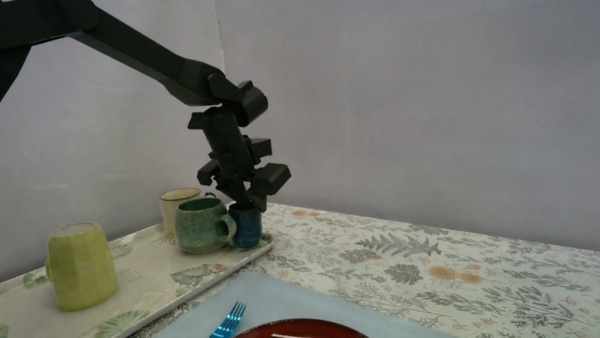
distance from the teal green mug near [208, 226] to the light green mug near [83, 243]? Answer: around 0.203m
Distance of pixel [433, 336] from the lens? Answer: around 0.394m
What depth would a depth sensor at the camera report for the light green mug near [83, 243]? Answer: around 0.481m
